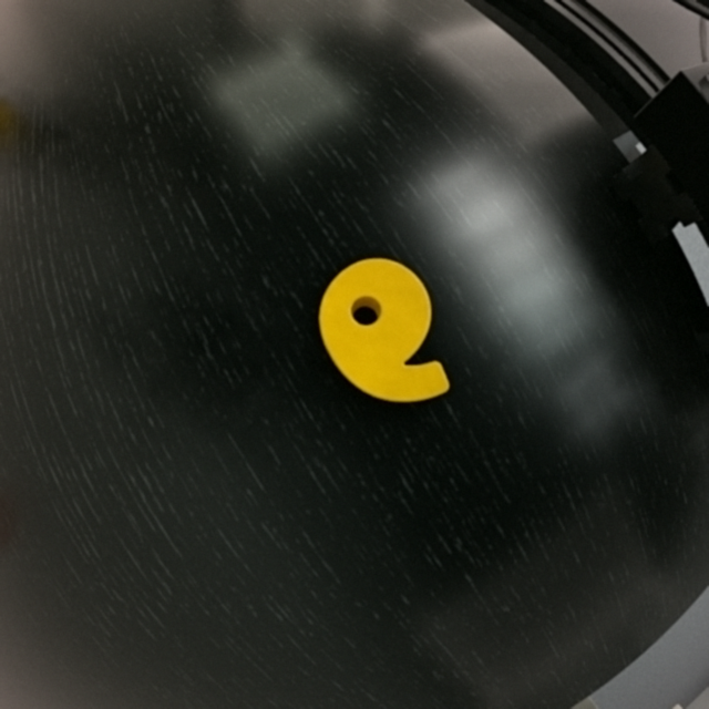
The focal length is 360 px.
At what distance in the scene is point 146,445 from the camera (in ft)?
0.319

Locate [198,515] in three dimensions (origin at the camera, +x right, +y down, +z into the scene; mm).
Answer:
(-48, 50, 96)

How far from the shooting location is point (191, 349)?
0.099 meters

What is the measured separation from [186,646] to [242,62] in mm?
232

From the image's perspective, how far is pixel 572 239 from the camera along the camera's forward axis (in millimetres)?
101

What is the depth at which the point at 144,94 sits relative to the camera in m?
0.108

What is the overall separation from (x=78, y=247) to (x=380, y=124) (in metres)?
0.120

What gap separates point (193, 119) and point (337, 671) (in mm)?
210

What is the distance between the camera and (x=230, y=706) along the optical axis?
89 mm

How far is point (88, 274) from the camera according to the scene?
0.102 meters

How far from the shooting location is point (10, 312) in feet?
0.332

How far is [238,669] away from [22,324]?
0.525ft

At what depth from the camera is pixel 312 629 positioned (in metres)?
0.092

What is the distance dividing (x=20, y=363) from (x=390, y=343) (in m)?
0.145

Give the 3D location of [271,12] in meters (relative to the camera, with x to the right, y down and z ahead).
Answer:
(-0.039, -0.163, 0.110)

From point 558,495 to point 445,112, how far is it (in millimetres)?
136

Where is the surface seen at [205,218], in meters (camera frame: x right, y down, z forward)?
(-0.048, -0.044, 0.102)

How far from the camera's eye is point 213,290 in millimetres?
100
